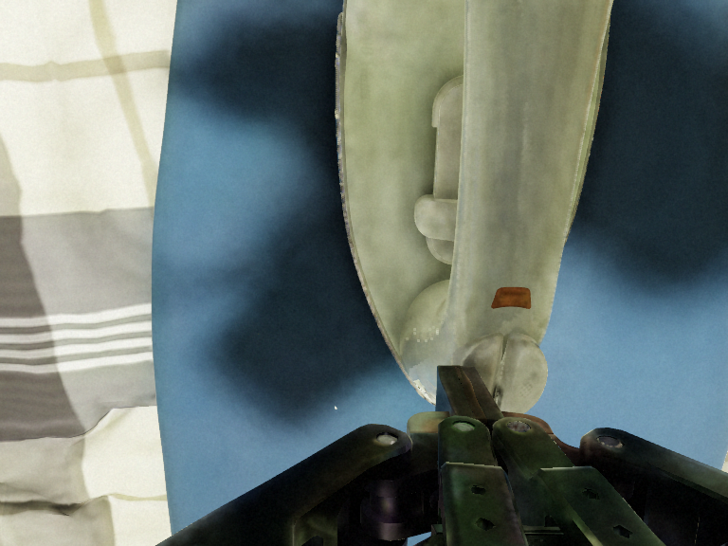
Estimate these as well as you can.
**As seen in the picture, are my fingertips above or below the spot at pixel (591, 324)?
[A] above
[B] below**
B

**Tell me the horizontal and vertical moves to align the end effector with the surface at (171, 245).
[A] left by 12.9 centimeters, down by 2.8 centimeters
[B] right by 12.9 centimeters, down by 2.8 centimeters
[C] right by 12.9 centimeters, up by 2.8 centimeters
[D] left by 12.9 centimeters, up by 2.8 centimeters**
D

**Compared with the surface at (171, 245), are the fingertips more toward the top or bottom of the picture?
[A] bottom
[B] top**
A

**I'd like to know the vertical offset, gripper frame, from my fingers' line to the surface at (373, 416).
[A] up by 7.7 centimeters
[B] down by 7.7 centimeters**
B

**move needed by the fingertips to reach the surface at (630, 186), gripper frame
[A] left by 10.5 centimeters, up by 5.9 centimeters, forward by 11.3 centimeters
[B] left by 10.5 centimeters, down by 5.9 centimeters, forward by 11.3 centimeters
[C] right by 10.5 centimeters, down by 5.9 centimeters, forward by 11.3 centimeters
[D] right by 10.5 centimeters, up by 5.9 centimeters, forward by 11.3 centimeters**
D

